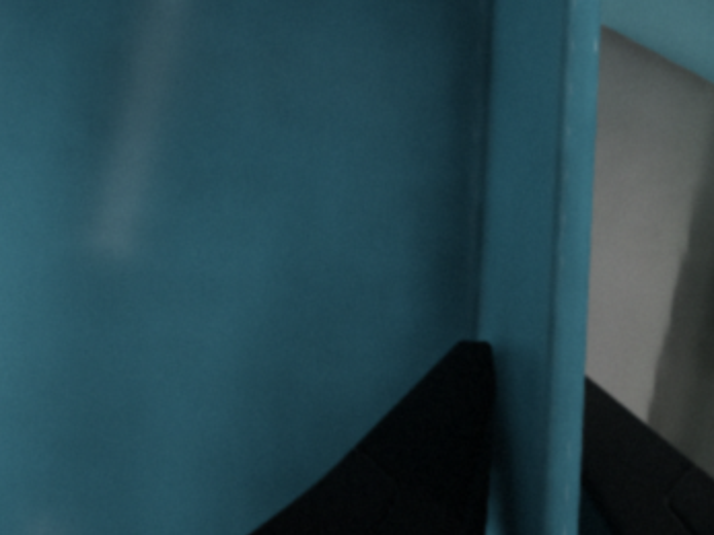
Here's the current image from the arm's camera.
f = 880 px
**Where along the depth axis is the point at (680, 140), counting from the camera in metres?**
0.35 meters

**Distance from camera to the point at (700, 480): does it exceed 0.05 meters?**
yes

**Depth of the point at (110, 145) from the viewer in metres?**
0.16 meters

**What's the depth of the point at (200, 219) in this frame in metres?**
0.16 meters

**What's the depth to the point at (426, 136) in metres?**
0.15 meters

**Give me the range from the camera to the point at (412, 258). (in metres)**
0.15 meters

